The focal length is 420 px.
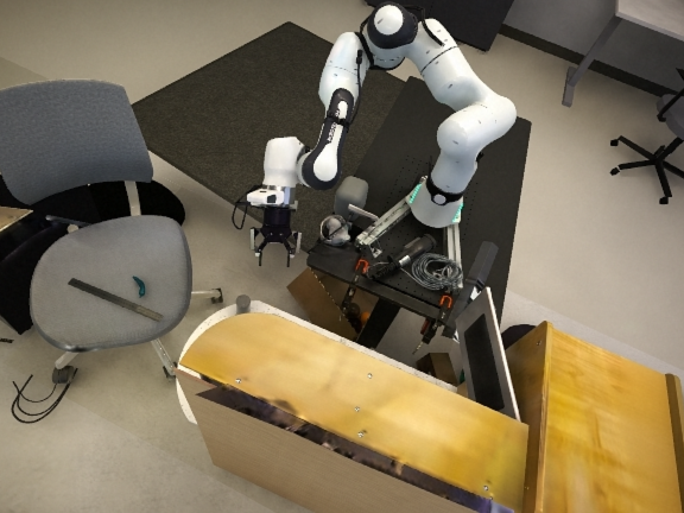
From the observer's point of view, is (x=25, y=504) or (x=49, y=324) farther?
(x=25, y=504)

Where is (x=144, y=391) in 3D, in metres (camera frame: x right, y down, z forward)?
(-0.767, 0.522, 1.603)

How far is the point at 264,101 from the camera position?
108.15 inches

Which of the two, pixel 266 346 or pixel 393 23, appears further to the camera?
pixel 393 23

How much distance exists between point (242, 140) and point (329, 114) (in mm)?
1612

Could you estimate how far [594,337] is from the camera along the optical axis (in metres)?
2.164

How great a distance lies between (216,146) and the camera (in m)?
2.428

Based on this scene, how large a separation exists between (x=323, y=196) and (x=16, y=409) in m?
1.646

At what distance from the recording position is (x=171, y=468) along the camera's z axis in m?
1.477

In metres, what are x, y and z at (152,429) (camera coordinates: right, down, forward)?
(-0.703, 0.640, 1.535)

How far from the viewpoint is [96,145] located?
133.7cm

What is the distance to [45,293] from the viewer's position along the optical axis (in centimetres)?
126.4

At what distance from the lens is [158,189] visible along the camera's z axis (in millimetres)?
2115

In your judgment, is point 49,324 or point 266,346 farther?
point 49,324

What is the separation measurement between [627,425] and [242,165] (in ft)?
6.910

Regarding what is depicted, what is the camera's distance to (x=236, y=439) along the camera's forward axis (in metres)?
0.995

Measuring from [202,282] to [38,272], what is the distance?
0.697 metres
